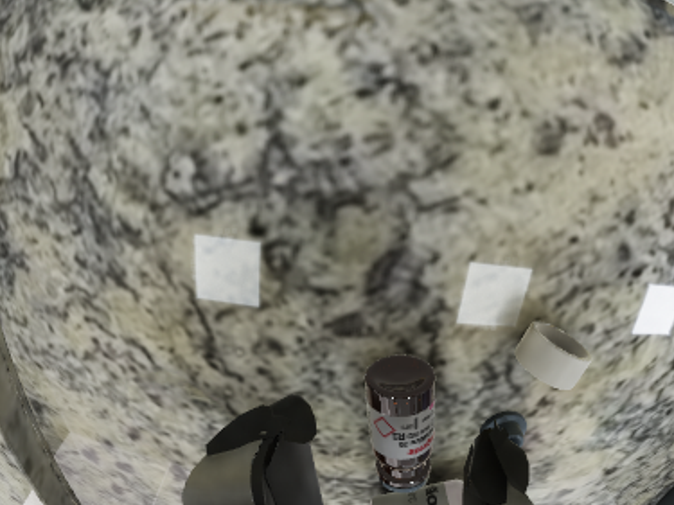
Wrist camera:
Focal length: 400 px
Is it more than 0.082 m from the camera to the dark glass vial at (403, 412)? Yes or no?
Yes
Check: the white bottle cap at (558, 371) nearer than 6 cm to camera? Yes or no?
No
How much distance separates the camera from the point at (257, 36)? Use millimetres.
95 mm
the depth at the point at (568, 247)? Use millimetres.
109 mm
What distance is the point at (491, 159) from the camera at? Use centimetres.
10.2 cm
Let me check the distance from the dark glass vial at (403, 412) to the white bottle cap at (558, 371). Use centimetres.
4.7 cm
